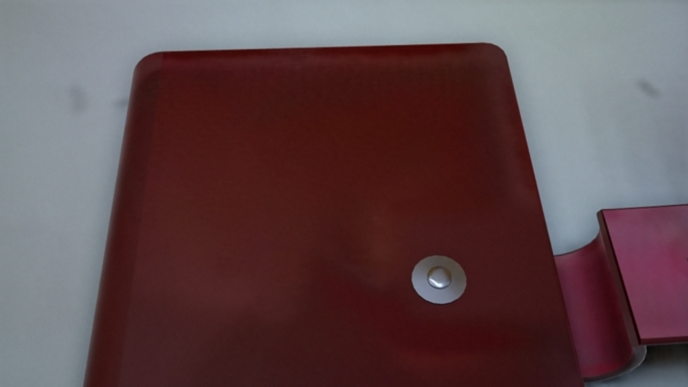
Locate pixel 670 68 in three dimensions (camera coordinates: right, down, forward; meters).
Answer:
(0.075, -0.029, 0.172)

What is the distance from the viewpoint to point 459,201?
13.1 cm

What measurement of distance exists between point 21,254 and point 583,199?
11.4 cm

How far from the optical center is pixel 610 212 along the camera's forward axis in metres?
0.129

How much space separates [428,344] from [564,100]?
77 millimetres

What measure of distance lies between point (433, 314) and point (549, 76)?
0.254 feet

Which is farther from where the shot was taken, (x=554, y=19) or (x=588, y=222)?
(x=554, y=19)

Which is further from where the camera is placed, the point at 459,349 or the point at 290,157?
the point at 290,157

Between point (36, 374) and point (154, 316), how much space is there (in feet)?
0.105

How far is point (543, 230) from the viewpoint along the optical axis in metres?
0.128

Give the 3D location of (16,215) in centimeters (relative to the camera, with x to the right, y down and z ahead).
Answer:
(-6.8, 0.4, 15.4)

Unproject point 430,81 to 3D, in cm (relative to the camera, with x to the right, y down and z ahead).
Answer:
(1.7, -2.2, 14.8)

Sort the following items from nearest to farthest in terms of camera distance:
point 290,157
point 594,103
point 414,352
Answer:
1. point 414,352
2. point 290,157
3. point 594,103

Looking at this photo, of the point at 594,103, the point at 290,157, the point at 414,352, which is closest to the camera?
the point at 414,352

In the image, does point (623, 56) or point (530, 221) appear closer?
point (530, 221)

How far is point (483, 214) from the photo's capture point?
0.130m

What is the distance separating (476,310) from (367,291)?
1.8 cm

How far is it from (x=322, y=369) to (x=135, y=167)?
52mm

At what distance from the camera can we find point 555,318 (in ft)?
0.389

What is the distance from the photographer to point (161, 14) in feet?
0.614

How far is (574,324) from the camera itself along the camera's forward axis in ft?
0.440

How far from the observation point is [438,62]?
151 mm

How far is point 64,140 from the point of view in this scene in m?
0.165
